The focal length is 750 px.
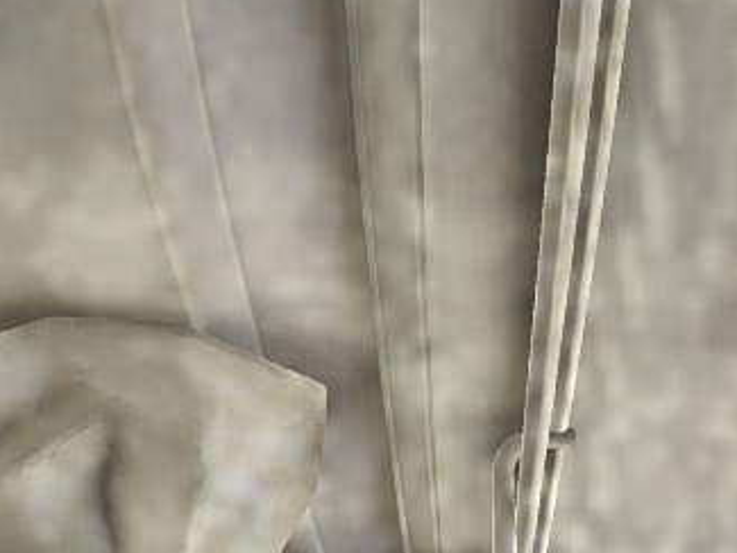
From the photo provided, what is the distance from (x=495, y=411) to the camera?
0.522 feet

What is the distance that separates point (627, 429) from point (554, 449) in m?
0.019

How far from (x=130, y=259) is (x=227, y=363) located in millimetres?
27

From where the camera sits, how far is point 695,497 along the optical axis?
18.1 cm

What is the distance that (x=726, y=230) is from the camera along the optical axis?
0.404 feet

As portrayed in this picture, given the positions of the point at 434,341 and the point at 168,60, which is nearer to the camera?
the point at 168,60

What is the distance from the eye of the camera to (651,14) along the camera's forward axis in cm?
9.9

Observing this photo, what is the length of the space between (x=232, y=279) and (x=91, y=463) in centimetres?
4.6

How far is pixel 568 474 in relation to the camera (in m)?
0.175

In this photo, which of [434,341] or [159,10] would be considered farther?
[434,341]

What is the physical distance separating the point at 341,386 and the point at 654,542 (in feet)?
0.349

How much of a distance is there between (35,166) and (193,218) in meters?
0.031

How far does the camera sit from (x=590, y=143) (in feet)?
0.354

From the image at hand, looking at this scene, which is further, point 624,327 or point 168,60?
point 624,327

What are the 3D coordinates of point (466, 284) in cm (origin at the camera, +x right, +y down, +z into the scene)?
(1.8, 0.1, 13.6)

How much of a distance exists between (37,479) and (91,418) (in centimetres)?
1.5

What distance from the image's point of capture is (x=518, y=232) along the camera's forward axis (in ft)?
0.416

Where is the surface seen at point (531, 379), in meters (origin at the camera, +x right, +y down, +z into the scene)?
(0.025, 0.016, 0.113)

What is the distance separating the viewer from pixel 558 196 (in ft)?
0.292

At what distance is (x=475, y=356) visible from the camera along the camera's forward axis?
0.148 m

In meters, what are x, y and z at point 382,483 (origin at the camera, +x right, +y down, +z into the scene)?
(0.003, 0.055, 0.196)
